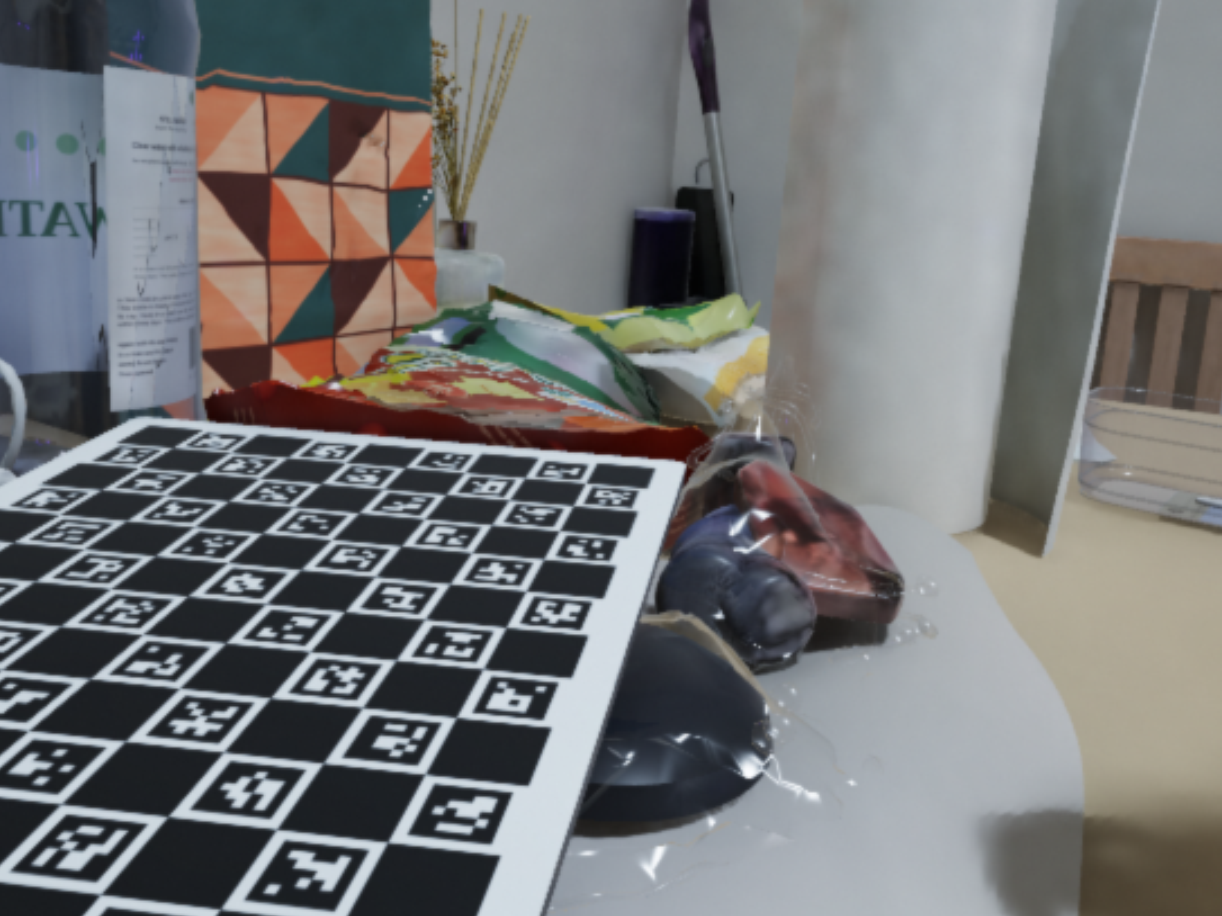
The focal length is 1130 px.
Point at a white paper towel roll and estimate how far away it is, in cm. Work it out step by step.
Pixel: (930, 68)
Edge pixels: (787, 146), (1120, 209)
Span in pixels = sqrt((1120 - 787)^2 + (209 - 146)^2) = 339 px
Real span ≈ 14.7 cm
Depth = focal length * real span / span in pixels = 1130 * 14.7 / 339 = 49.0 cm
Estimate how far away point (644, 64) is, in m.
1.489
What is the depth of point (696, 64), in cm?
148.0
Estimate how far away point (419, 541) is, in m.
0.318
